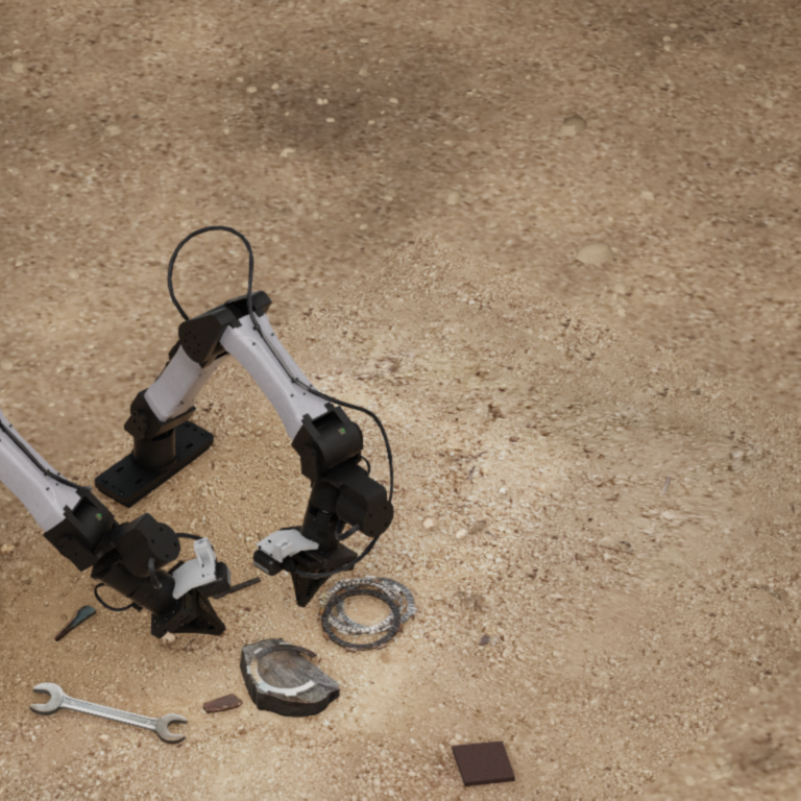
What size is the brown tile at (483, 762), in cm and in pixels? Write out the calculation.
True size ≈ 7.0 cm
Opposite edges: (458, 766), (508, 760)
Size in pixels = √((508 − 458)² + (766 − 760)²) = 50 px
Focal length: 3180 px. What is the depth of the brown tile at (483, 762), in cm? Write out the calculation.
Depth = focal length × true size / size in pixels = 3180 × 7.0 / 50 = 445.2 cm
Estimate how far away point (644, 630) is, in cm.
453.8
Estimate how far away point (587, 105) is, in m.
5.575
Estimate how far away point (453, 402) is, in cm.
490.0
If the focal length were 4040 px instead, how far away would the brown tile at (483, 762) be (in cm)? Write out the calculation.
Depth = focal length × true size / size in pixels = 4040 × 7.0 / 50 = 565.6 cm
